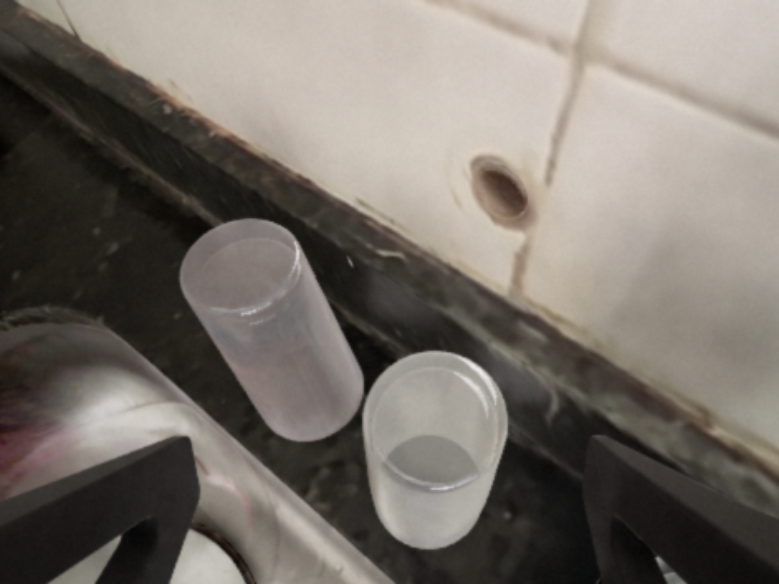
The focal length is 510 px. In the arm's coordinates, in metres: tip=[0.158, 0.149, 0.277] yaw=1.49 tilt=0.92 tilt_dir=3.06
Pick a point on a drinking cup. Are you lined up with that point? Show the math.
Drinking cup: at (311, 374)
Going straight down, the gripper lands at: (414, 561)
Error right in the picture ≈ -0.048 m
Error up in the picture ≈ 0.071 m
Picture right, in the arm's axes = (cos(yaw), sin(yaw)) = (cos(1.49), sin(1.49)) = (0.081, 0.997)
Picture up, in the arm's axes = (-sin(yaw), cos(yaw)) = (-0.997, 0.081)
Move = error right × picture right + error up × picture up = -0.048 × (0.081, 0.997) + 0.071 × (-0.997, 0.081) = (-0.075, -0.042) m
New position = tip + move = (0.158, 0.149) + (-0.075, -0.042) = (0.083, 0.107) m
Length of the move = √((-0.075)² + (-0.042)²) = 0.086 m
Lined up (within 0.02 m)? 0.086 ≥ 0.02, so no
